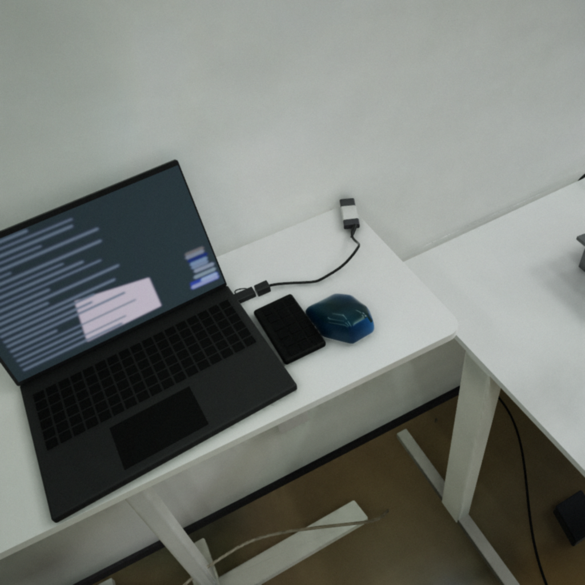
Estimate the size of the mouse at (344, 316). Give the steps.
True size ~ 7.8 cm
Opposite edges: (319, 332), (364, 305)
Size in pixels = sqrt((364 - 319)**2 + (332 - 305)**2) = 52 px
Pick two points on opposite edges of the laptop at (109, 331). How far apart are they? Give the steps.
True size ~ 37.3 cm
Opposite edges: (46, 211), (176, 456)
Size in pixels = sqrt((176 - 46)**2 + (456 - 211)**2) = 277 px
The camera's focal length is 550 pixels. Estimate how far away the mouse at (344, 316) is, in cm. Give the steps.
Depth = focal length * true size / size in pixels = 550 * 7.8 / 52 = 82.5 cm
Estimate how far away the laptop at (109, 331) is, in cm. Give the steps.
Depth = focal length * true size / size in pixels = 550 * 37.3 / 277 = 74.1 cm
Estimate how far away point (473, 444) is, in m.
1.202
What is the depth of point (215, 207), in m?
0.933
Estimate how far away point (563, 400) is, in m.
0.939
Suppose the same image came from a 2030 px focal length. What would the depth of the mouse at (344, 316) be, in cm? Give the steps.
Depth = focal length * true size / size in pixels = 2030 * 7.8 / 52 = 304.5 cm
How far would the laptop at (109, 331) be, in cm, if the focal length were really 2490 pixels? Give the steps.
Depth = focal length * true size / size in pixels = 2490 * 37.3 / 277 = 335.3 cm
